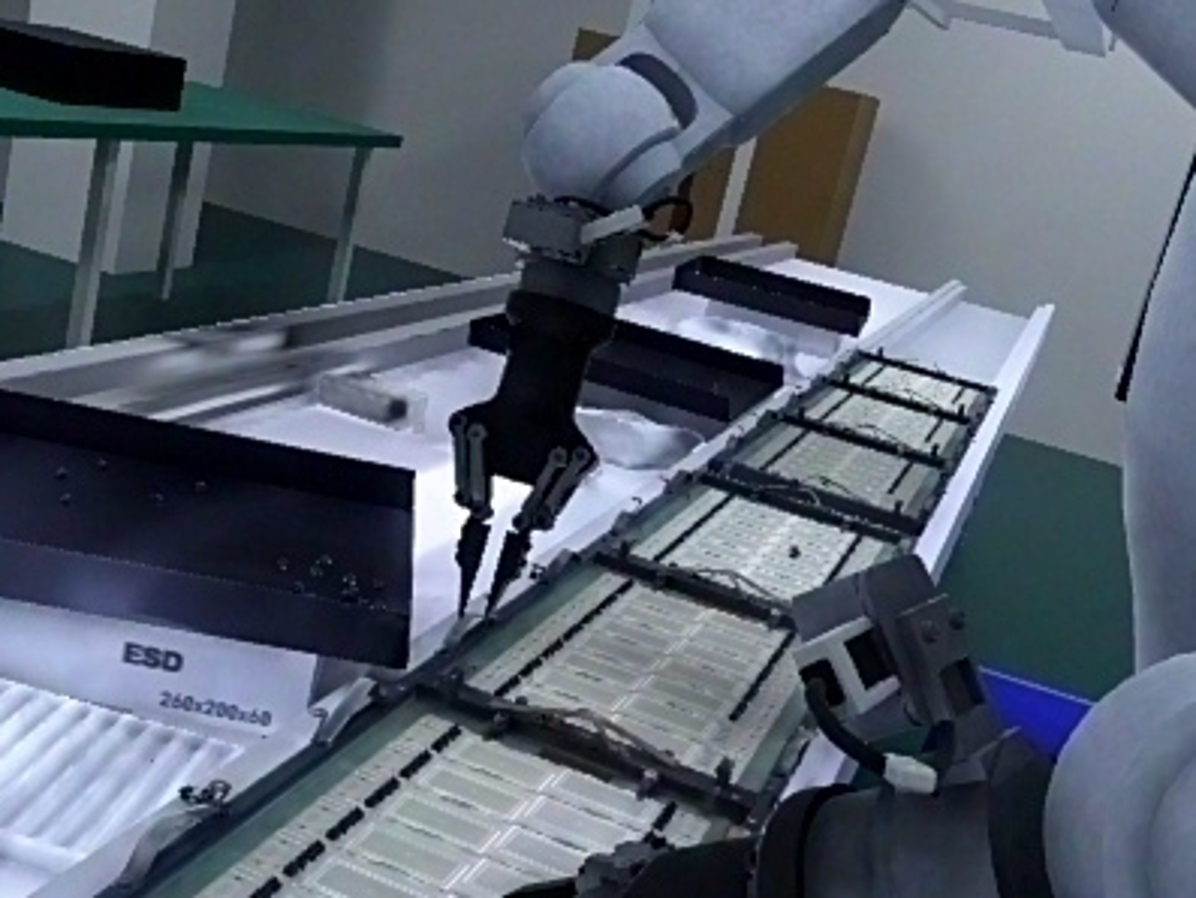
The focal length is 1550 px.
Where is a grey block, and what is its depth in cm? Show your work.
Location: (405, 411)
Endpoints: (319, 381), (424, 416)
Apparent size = √((424 - 319)² + (416 - 381)²) = 111 px
Actual size ≈ 12.9 cm
Distance = focal length · actual size / apparent size = 1550 · 12.9 / 111 = 180.1 cm
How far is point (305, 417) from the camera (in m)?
1.761
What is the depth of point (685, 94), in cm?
95.3
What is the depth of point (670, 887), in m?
0.440
